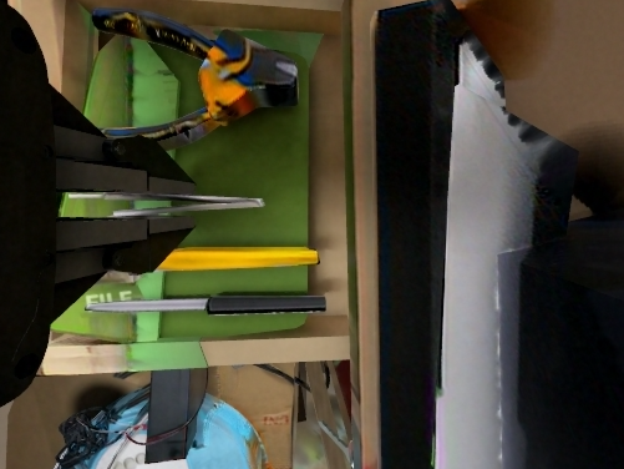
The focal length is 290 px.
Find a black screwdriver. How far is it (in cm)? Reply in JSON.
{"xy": [186, 304], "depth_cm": 17.4}
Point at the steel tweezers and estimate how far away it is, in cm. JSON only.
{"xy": [138, 212], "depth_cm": 15.0}
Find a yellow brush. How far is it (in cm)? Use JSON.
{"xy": [217, 257], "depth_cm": 16.6}
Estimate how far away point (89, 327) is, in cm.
17.2
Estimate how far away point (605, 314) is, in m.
0.076
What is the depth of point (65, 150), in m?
0.087
